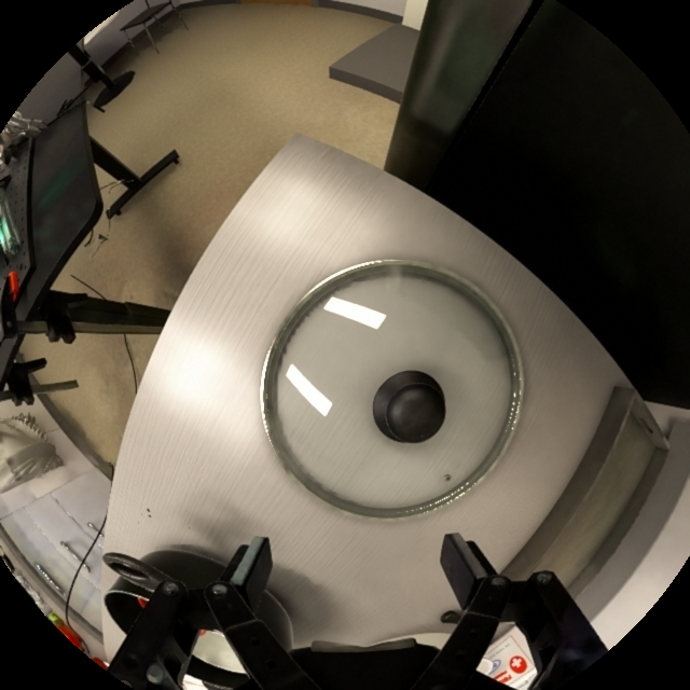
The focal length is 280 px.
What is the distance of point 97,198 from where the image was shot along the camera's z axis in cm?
19.2

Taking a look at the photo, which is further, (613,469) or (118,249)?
(118,249)

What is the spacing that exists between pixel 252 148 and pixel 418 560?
167.8cm

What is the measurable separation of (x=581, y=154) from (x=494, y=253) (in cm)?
14.5

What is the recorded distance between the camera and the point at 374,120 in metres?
1.169

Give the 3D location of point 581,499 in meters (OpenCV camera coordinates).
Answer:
(0.289, 0.189, 0.215)

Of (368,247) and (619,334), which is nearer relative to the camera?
(368,247)

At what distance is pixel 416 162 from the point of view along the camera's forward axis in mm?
315

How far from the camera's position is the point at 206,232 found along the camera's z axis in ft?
3.808

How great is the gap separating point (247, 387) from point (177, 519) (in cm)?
19.9

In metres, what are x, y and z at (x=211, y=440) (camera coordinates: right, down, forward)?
(-0.131, 0.094, 0.242)

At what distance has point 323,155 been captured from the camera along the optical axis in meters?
0.241

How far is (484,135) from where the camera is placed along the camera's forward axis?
0.208 m

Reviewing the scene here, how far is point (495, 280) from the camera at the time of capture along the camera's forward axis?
24.6 centimetres

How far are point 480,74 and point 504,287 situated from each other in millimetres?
212

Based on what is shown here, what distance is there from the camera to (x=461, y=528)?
0.815ft

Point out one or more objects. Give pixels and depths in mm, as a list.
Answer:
- glass lid [385,388]: 211 mm

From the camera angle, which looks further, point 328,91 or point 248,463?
point 328,91
